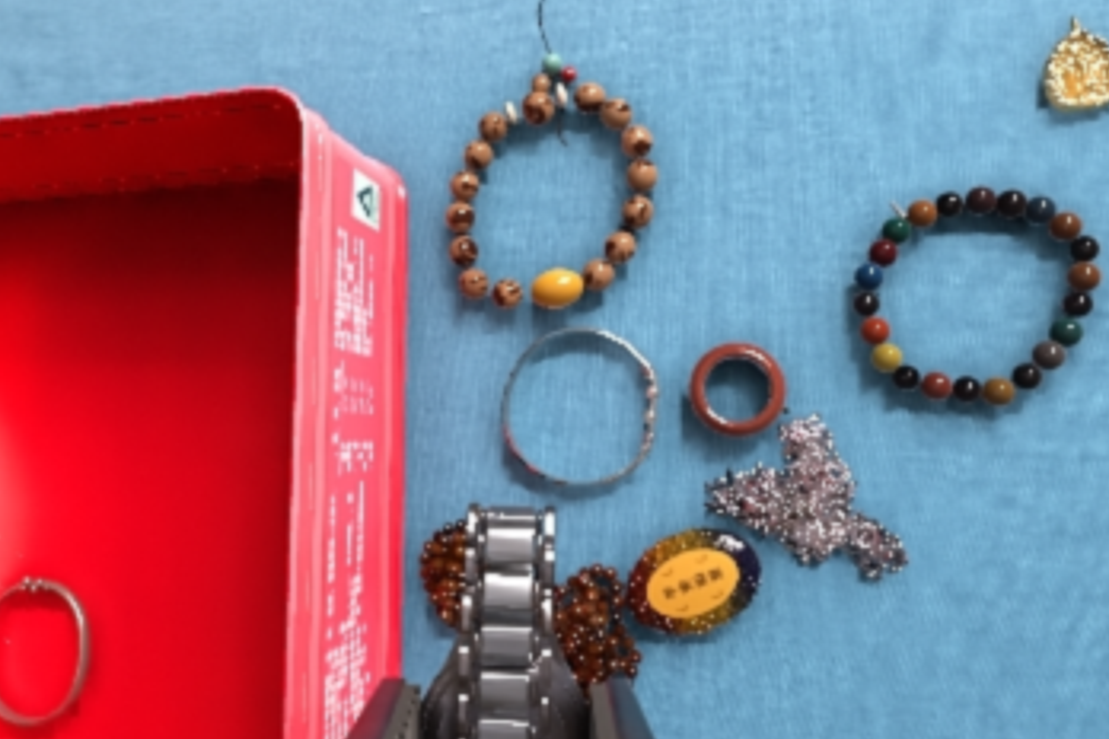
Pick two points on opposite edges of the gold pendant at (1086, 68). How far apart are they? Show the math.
Physical span: about 2.4 cm
Opposite edges: (1055, 108), (1107, 42)
Apparent span = sqrt((1107 - 1055)^2 + (108 - 42)^2) = 84 px
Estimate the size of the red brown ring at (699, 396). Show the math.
Physical span: about 2.8 cm
Opposite edges: (689, 390), (786, 390)
Apparent span = 786 - 689 = 97 px
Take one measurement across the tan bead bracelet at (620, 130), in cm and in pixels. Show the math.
Physical span: about 4.1 cm
Opposite edges: (588, 82), (656, 183)
Apparent span = sqrt((656 - 588)^2 + (183 - 82)^2) = 122 px
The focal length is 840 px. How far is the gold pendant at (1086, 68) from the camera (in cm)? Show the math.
Distance = focal length * physical span / apparent span = 840 * 2.4 / 84 = 24.0 cm
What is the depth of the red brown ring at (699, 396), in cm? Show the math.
Distance = focal length * physical span / apparent span = 840 * 2.8 / 97 = 24.2 cm
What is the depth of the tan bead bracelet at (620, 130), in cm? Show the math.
Distance = focal length * physical span / apparent span = 840 * 4.1 / 122 = 28.2 cm
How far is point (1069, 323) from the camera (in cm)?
23.6
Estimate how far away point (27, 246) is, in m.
0.331
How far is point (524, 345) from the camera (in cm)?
27.9
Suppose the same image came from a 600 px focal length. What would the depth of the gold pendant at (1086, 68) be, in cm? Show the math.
Distance = focal length * physical span / apparent span = 600 * 2.4 / 84 = 17.1 cm
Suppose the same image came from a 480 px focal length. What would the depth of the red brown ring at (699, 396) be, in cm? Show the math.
Distance = focal length * physical span / apparent span = 480 * 2.8 / 97 = 13.9 cm
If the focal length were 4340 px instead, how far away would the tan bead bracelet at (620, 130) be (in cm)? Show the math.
Distance = focal length * physical span / apparent span = 4340 * 4.1 / 122 = 145.9 cm
